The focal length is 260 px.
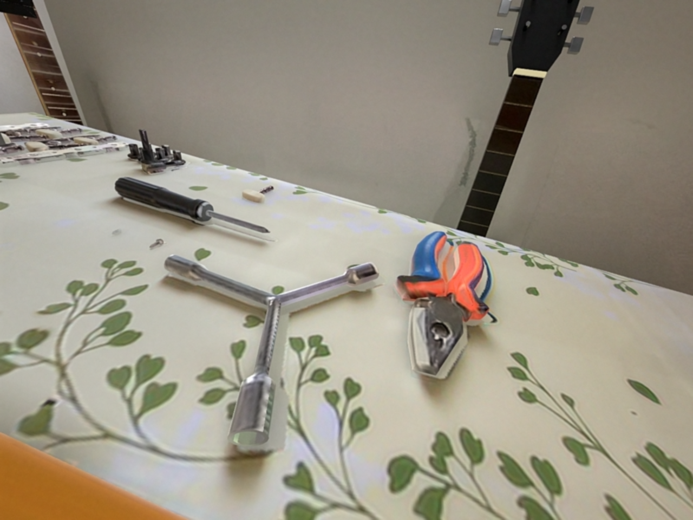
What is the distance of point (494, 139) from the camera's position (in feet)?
1.324

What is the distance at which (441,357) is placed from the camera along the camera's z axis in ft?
0.447

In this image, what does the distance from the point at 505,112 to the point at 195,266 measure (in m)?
0.463

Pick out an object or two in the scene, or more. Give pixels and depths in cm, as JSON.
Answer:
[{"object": "metal tuner strip", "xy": [43, 154], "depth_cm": 24.5}, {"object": "black guitar", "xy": [534, 33], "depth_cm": 36.9}, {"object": "black handled screwdriver", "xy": [135, 188], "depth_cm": 20.6}]

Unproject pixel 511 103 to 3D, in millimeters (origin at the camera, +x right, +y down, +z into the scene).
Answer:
(245, -231, 385)

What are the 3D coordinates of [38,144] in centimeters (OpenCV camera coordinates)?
(-30.2, -11.3, 25.5)

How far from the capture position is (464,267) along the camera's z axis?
0.677 ft

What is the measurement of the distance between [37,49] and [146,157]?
0.514 meters

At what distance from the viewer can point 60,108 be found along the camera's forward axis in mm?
518

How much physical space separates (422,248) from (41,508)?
21.9 centimetres

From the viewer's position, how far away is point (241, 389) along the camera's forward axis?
103 millimetres

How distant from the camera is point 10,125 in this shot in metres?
0.286

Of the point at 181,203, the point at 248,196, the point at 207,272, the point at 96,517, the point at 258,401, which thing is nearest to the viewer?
the point at 96,517

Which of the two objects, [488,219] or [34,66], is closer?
[488,219]

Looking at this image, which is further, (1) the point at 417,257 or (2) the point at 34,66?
(2) the point at 34,66

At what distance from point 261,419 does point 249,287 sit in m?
0.074

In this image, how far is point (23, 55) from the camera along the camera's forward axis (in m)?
0.467

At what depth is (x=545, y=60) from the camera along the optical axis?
0.370 meters
